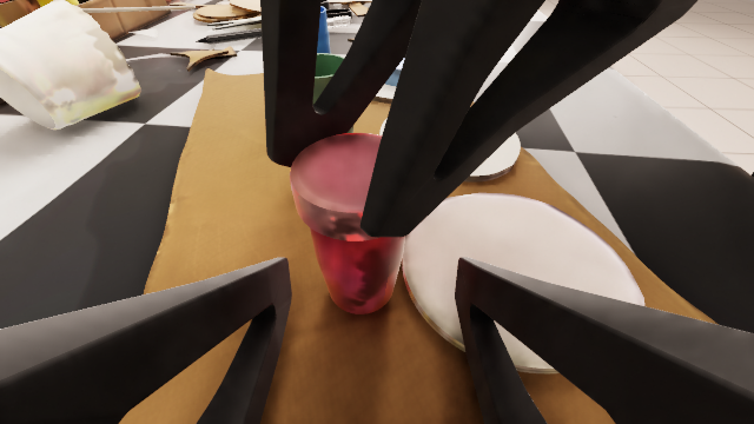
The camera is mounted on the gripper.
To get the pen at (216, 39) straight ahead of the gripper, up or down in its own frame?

Up

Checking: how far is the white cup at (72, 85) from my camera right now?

About 17.5 centimeters

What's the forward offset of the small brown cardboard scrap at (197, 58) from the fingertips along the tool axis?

About 20.7 centimeters

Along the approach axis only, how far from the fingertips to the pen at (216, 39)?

About 25.9 centimeters

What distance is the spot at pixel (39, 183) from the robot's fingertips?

About 17.8 centimeters

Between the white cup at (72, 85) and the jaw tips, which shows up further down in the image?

The jaw tips

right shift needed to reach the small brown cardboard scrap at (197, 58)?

Nope

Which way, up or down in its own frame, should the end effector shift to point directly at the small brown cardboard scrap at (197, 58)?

Up

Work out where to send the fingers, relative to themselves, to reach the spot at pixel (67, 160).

Left by 16.3 centimeters; up by 1.6 centimeters; forward by 8.6 centimeters

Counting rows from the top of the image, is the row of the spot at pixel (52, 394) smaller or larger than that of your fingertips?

Larger

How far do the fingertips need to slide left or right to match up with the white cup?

Left by 16.7 centimeters

